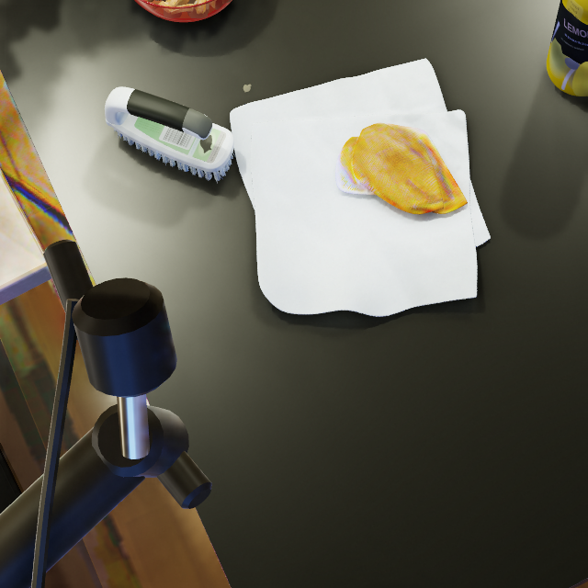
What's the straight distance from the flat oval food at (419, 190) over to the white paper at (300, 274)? About 0.114 metres.
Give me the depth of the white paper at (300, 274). About 1.085 metres.
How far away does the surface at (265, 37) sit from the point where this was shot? About 1.171 metres.
